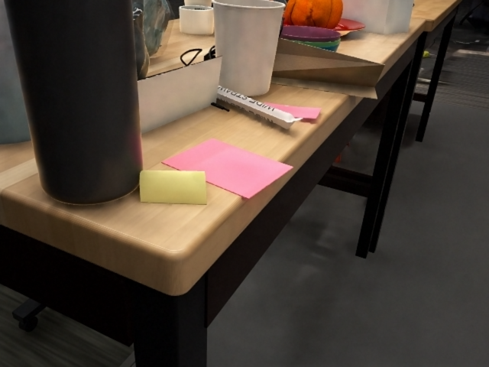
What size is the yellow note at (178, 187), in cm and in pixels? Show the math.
Physical size ~ 5.4 cm
Edges: (139, 186), (206, 188)
Size in the image = sqrt((206 - 139)**2 + (188 - 186)**2) = 67 px
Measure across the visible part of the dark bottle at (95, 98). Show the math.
Physical size ~ 8.0 cm
Edges: (24, 104), (138, 96)
Size in the image = sqrt((138 - 24)**2 + (104 - 96)**2) = 114 px
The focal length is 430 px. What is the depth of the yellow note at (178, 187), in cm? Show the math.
Depth = focal length * physical size / size in the image = 430 * 5.4 / 67 = 34.7 cm
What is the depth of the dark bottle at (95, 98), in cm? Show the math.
Depth = focal length * physical size / size in the image = 430 * 8.0 / 114 = 30.2 cm
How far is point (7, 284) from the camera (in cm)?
42.2
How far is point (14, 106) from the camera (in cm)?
42.4
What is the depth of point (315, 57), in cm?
64.5
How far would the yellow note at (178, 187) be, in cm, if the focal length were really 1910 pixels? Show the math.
Depth = focal length * physical size / size in the image = 1910 * 5.4 / 67 = 153.9 cm
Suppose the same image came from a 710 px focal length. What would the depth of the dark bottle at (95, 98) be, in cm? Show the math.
Depth = focal length * physical size / size in the image = 710 * 8.0 / 114 = 49.8 cm
